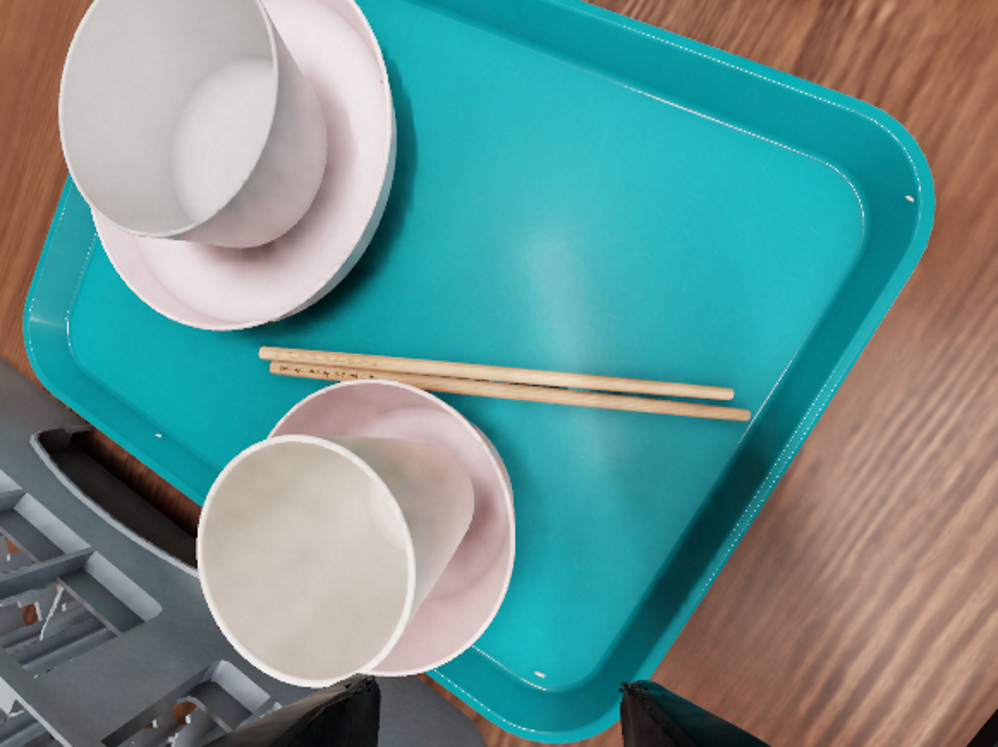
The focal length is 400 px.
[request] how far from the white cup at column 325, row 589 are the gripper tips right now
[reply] About 12.1 centimeters.
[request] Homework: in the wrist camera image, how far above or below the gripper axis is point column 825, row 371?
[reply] Up: 6.4 centimeters.
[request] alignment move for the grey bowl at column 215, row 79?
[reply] Left: 16.1 centimeters, then up: 22.6 centimeters.
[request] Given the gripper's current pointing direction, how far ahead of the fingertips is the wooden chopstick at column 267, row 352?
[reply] About 15.2 centimeters.
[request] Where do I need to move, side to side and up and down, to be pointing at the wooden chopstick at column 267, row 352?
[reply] Left: 13.4 centimeters, then up: 7.9 centimeters.
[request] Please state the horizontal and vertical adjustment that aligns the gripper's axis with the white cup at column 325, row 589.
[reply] Left: 7.4 centimeters, then down: 2.3 centimeters.
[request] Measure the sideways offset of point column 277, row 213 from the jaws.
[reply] Left: 11.3 centimeters.
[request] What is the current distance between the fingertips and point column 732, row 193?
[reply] About 20.2 centimeters.
